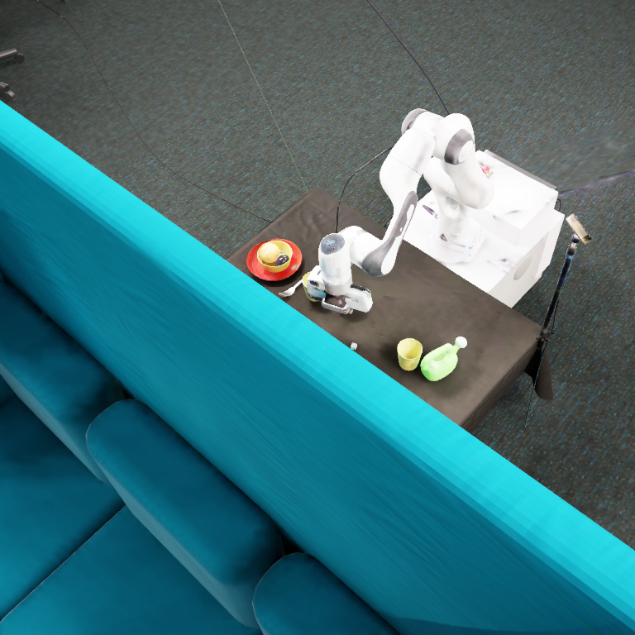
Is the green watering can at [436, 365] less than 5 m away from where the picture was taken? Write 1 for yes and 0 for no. 1
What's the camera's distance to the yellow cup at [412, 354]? 2.19 m from the camera.
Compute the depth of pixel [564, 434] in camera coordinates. 2.63 m, roughly.
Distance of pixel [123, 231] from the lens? The camera is 1.18 m from pixel [123, 231].
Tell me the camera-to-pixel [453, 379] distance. I'd say 2.14 m.
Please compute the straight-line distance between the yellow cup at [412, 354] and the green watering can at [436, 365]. Straight line: 0.12 m.
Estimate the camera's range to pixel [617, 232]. Approximately 3.20 m.
